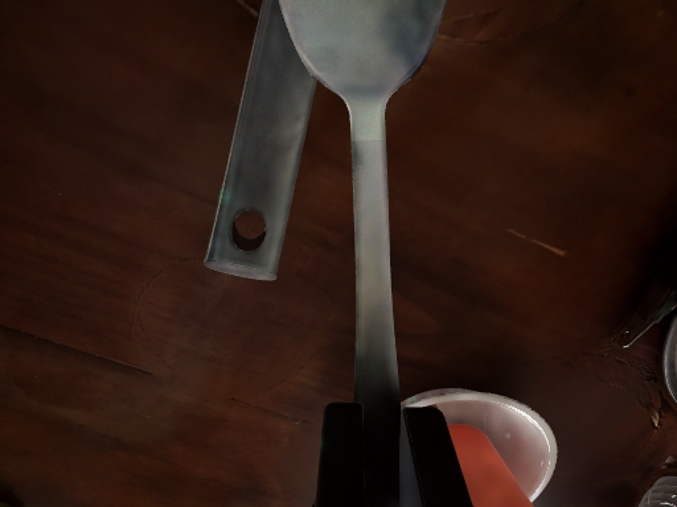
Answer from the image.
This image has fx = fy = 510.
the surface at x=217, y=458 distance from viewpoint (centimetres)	36.0
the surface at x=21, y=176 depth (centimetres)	25.4
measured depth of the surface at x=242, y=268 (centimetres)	16.4
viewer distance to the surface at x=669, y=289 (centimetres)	28.8
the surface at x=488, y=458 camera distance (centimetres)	31.6
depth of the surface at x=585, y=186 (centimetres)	27.3
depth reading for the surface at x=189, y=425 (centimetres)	34.3
